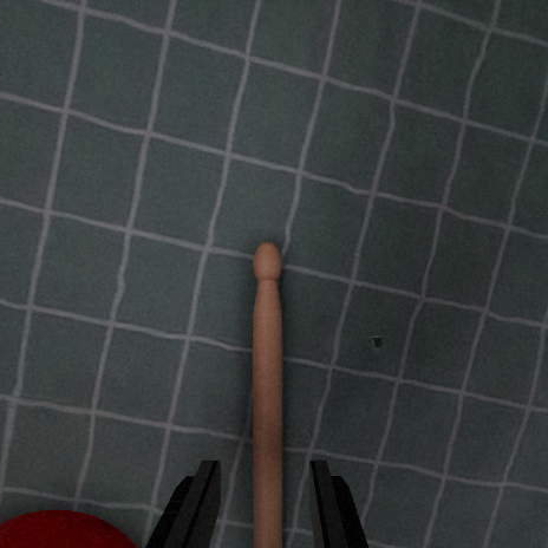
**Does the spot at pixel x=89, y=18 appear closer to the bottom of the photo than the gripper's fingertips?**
No

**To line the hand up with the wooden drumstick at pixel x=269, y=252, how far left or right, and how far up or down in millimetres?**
Right: 1 mm / up: 96 mm

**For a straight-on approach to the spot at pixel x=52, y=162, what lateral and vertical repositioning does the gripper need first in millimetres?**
Left: 104 mm / up: 140 mm

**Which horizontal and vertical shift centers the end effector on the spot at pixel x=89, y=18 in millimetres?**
Left: 84 mm / up: 207 mm

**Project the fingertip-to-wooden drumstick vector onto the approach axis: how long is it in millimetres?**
23 mm

